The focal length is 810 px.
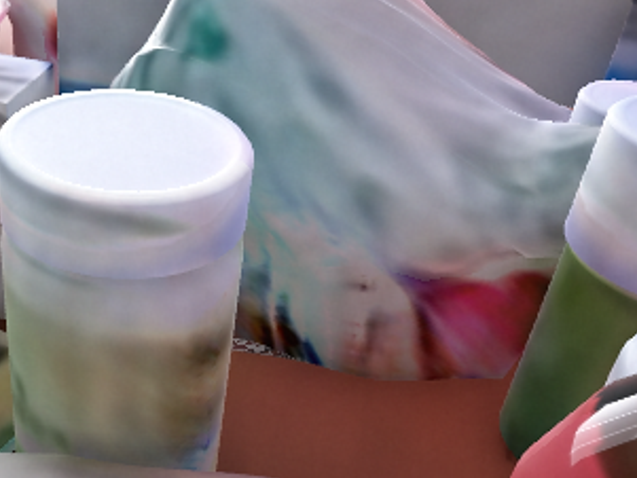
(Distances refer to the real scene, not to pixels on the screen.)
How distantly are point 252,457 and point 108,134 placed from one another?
0.102m

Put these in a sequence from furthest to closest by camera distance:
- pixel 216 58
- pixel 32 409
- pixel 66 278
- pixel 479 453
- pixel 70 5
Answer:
1. pixel 70 5
2. pixel 479 453
3. pixel 216 58
4. pixel 32 409
5. pixel 66 278

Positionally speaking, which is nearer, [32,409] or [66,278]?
[66,278]

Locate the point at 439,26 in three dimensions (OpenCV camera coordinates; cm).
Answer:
(3.7, -6.6, 25.8)

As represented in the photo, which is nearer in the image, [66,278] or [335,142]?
[66,278]

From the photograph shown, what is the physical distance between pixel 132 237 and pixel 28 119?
0.128ft

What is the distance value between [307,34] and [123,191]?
0.085m

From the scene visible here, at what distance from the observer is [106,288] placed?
5.69 inches

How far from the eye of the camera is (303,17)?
0.205 meters

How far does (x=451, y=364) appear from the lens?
0.825ft

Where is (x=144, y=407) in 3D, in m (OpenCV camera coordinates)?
(-0.035, 0.034, 0.161)

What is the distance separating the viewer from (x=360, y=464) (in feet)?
0.722

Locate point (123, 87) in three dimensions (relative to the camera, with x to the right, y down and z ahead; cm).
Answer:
(-5.3, -4.1, 21.7)

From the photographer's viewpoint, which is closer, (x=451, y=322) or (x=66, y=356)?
(x=66, y=356)

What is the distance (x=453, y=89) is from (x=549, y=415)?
0.093 m

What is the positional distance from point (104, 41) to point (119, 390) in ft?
0.465

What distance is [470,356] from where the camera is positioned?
9.87 inches

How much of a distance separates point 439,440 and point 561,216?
0.233ft

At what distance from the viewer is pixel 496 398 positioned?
253 mm

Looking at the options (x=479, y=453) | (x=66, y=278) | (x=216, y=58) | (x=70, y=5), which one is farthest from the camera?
(x=70, y=5)

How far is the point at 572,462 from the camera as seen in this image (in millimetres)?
74

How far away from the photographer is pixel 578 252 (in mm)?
198

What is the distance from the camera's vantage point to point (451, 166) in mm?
226
